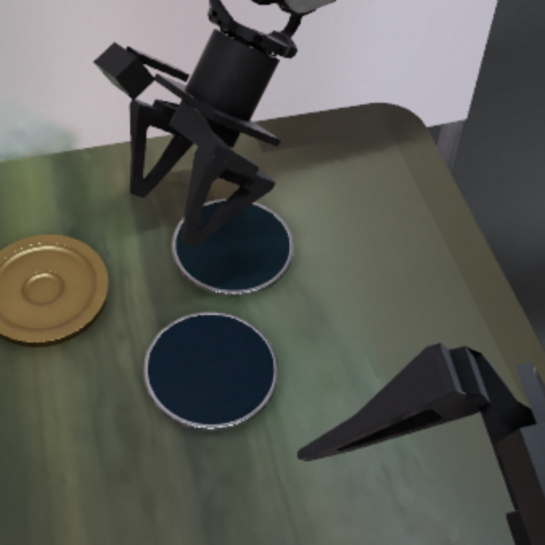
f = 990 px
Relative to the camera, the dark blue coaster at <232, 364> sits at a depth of 783 millimeters.
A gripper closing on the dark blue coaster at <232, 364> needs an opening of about 105 millimeters.
